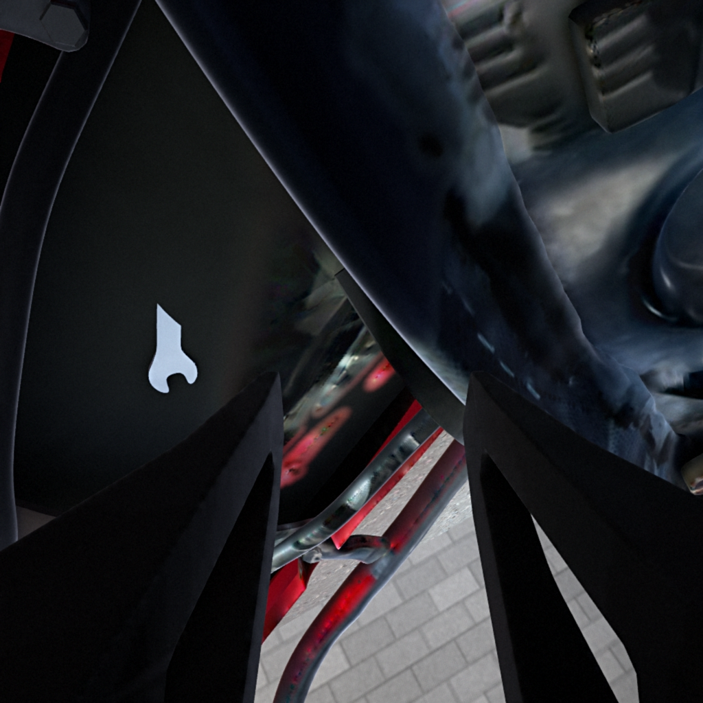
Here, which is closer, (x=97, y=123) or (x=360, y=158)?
(x=360, y=158)

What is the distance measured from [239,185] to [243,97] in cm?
11.8

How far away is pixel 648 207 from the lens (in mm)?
170

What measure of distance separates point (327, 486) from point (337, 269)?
0.191m

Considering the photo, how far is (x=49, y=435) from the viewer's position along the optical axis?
25.8 centimetres

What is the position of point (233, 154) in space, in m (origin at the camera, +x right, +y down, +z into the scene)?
(-0.042, -0.070, 0.201)

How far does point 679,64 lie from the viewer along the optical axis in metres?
0.125

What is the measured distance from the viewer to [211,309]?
241mm

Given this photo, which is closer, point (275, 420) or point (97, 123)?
point (275, 420)

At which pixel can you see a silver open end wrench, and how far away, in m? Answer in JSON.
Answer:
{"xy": [174, 360], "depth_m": 0.252}

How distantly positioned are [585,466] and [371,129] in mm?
81

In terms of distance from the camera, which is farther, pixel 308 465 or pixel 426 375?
pixel 308 465

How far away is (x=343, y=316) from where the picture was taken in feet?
0.876

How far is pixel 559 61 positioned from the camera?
0.423 feet

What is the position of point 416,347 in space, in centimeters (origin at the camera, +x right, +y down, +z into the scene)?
(1.6, -0.1, 14.2)

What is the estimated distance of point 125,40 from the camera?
175 millimetres

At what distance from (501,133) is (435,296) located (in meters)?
0.044

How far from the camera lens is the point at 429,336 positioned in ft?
0.453
